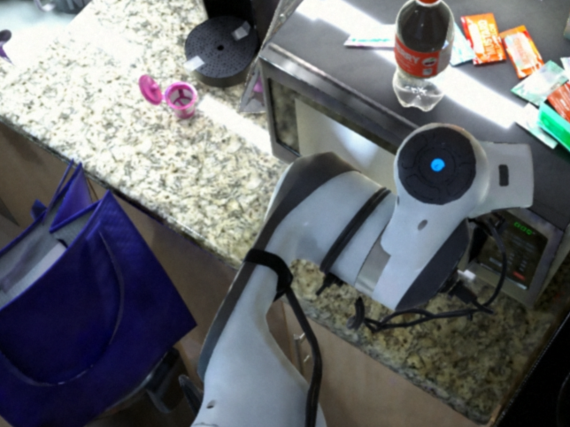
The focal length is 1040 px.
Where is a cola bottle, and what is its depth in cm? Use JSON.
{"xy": [428, 25], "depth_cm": 121.0}
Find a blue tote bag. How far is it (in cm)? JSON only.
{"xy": [33, 303], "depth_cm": 140.6}
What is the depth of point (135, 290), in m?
1.58
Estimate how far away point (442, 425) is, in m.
1.76
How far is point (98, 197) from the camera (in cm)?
183.2
